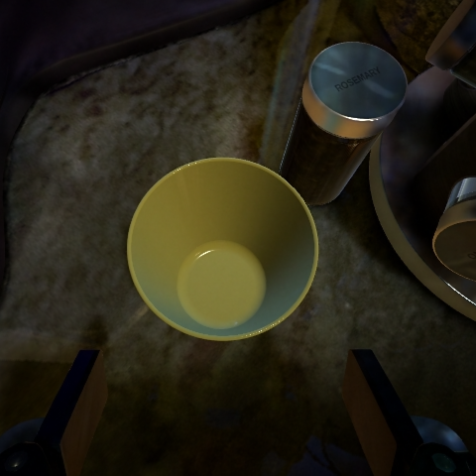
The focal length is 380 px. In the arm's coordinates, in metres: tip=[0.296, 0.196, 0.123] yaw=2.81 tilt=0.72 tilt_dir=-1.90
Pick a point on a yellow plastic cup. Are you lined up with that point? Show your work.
Yellow plastic cup: at (197, 248)
Spot straight below the gripper: (223, 355)
Gap right in the image: about -0.016 m
Gap up in the image: about 0.062 m
Image right, in the arm's axes = (cos(yaw), sin(yaw)) = (cos(2.81), sin(2.81)) = (-0.946, 0.326)
Image up, in the arm's axes = (-sin(yaw), cos(yaw)) = (-0.326, -0.946)
Move = gap right * image right + gap up * image up = -0.016 * (-0.946, 0.326) + 0.062 * (-0.326, -0.946) = (-0.005, -0.064) m
Target = tip + move = (0.296, 0.196) + (-0.005, -0.064) = (0.291, 0.132) m
Distance to move = sqrt((-0.005)^2 + (-0.064)^2) = 0.064 m
Lined up (within 0.02 m)? 0.064 >= 0.02, so no
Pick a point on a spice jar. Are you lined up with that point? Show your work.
Spice jar: at (324, 164)
Spot straight below the gripper: (223, 355)
Gap right in the image: about 0.053 m
Gap up in the image: about 0.093 m
Image right, in the arm's axes = (cos(yaw), sin(yaw)) = (cos(2.81), sin(2.81)) = (-0.946, 0.326)
Image up, in the arm's axes = (-sin(yaw), cos(yaw)) = (-0.326, -0.946)
Move = gap right * image right + gap up * image up = 0.053 * (-0.946, 0.326) + 0.093 * (-0.326, -0.946) = (-0.080, -0.071) m
Target = tip + move = (0.296, 0.196) + (-0.080, -0.071) = (0.216, 0.125) m
Distance to move = sqrt((-0.080)^2 + (-0.071)^2) = 0.107 m
Lined up (within 0.02 m)? 0.107 >= 0.02, so no
